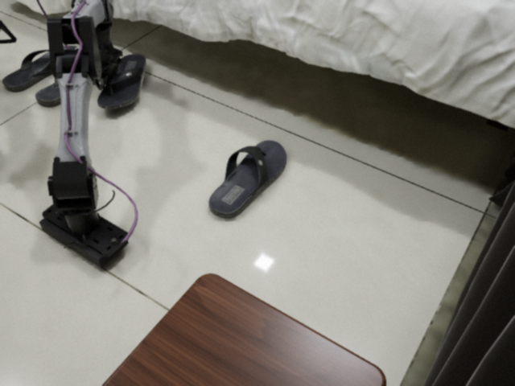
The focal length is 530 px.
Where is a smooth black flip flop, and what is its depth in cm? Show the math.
Position in the image: (250, 182)
Edge pixels: (228, 159), (260, 193)
Span in the image = √((260 - 228)² + (193 - 159)²) = 47 px
Physical span ≈ 11.8 cm
Distance = focal length × physical span / span in the image = 530 × 11.8 / 47 = 133.1 cm
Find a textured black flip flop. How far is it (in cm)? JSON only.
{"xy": [15, 82], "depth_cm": 153.8}
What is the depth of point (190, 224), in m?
1.185
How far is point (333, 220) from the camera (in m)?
1.197
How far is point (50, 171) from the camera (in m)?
1.303
